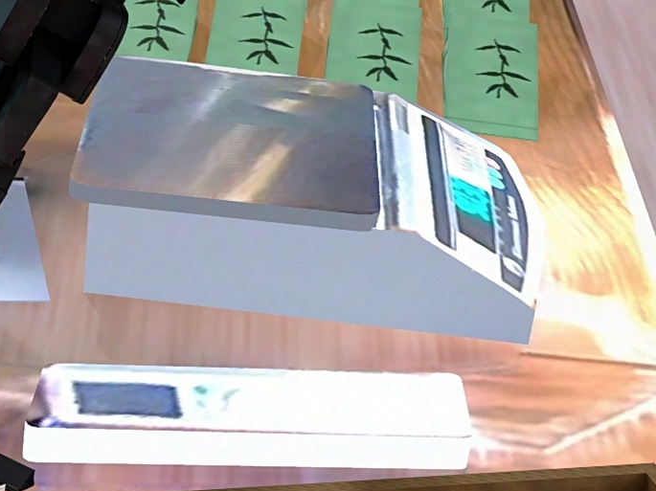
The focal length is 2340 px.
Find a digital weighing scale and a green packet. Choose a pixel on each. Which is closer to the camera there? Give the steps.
Digital weighing scale: at (304, 150), depth ~ 119.9 cm
Green packet: at (470, 57), depth ~ 146.4 cm
Compare the depths: 119.9 < 146.4
Closer: digital weighing scale
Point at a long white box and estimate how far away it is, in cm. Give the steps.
Pixel: (242, 398)
Opposite edges: (28, 412), (469, 420)
Span in the image = sqrt((469 - 28)**2 + (420 - 412)**2) = 441 px
Physical span ~ 20.1 cm
Depth = focal length * physical span / span in the image = 2340 * 20.1 / 441 = 106.7 cm
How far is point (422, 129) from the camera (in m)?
1.277
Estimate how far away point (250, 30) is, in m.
1.469
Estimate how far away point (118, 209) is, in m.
1.151
